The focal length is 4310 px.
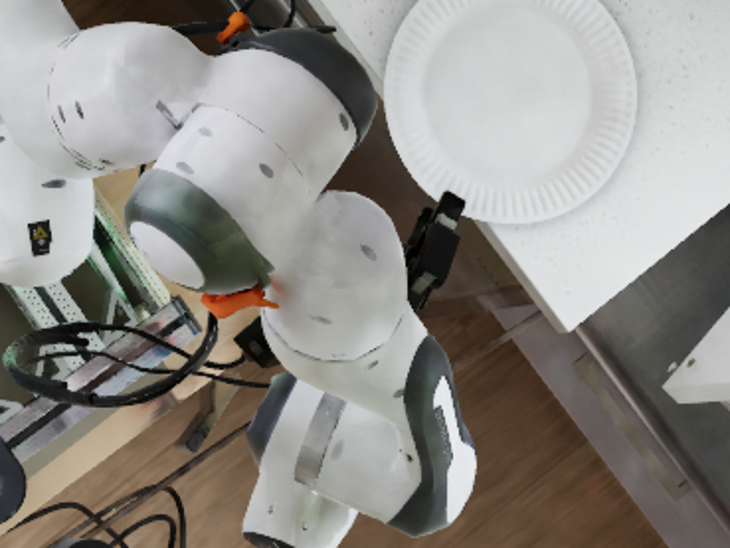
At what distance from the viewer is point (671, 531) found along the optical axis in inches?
179.14

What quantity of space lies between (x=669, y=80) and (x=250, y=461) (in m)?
0.99

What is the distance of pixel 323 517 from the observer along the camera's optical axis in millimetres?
3527

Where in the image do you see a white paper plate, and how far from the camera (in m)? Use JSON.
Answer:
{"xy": [545, 103], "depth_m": 3.747}

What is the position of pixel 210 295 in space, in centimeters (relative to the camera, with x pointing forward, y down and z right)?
(319.6, 1.6, -11.4)

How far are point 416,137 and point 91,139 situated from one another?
1.862ft

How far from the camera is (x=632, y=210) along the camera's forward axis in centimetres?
376.3

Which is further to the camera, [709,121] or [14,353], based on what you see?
[709,121]

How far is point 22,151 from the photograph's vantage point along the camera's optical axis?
3.38 m

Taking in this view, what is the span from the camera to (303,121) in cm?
313.8

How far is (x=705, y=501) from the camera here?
13.856 feet

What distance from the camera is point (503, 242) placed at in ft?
12.26

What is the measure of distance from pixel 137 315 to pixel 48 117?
0.58 meters

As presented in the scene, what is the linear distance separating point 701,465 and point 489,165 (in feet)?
1.85

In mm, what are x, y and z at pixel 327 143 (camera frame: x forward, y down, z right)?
(3151, -95, -27)

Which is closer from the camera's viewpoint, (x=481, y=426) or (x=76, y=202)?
(x=76, y=202)

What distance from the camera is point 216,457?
4599 millimetres
